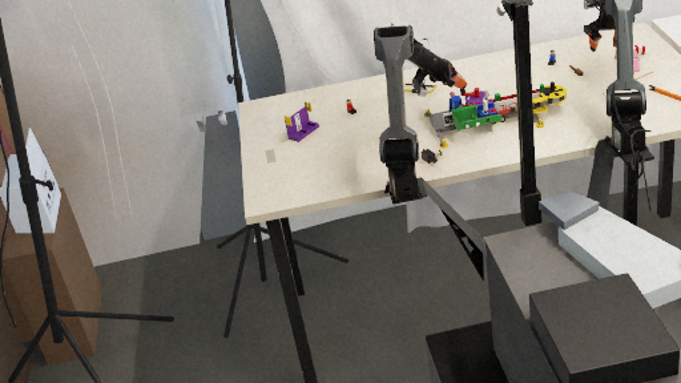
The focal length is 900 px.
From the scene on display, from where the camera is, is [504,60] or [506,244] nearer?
[506,244]

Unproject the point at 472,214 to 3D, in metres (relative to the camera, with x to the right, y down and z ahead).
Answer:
(0.504, 0.089, 3.423)

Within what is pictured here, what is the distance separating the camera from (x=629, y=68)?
7.479 feet

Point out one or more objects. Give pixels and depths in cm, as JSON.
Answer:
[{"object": "purple l-shaped toy", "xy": [303, 115], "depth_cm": 274.6}, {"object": "long red truss", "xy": [502, 103], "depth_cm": 257.3}, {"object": "large grey platform", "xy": [438, 124], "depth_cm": 262.4}]

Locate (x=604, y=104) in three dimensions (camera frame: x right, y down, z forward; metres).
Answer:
(0.767, -0.253, 2.610)

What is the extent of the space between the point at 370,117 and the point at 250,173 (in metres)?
0.428

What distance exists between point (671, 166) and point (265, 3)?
1.574 m

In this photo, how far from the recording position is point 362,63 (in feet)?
10.032

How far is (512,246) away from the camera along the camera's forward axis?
7.434 feet

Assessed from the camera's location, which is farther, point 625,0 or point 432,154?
point 432,154

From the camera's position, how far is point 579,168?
334.8 centimetres

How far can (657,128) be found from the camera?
2457mm

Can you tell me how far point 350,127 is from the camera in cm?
273.1

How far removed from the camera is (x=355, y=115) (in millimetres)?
2790

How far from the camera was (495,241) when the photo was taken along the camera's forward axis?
2.295 meters

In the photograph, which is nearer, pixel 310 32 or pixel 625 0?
pixel 625 0

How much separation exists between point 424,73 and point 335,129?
0.341 meters

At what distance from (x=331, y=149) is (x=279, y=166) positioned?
163 mm
